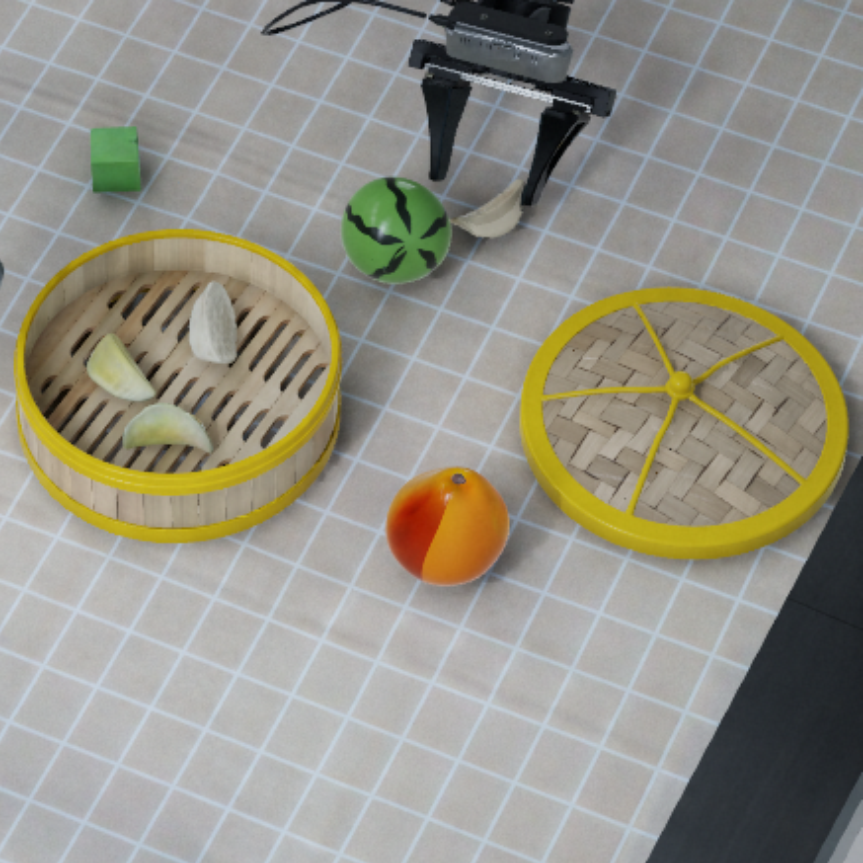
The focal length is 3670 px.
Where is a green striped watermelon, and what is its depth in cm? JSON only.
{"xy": [401, 247], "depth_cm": 249.3}
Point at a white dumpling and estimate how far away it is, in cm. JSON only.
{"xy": [208, 326], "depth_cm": 247.2}
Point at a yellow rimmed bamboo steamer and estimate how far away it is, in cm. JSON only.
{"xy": [68, 307], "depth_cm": 251.6}
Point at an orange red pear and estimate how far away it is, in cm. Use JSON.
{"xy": [431, 518], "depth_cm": 234.8}
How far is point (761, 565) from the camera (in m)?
2.399
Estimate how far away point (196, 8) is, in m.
2.716
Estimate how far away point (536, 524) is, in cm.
242.7
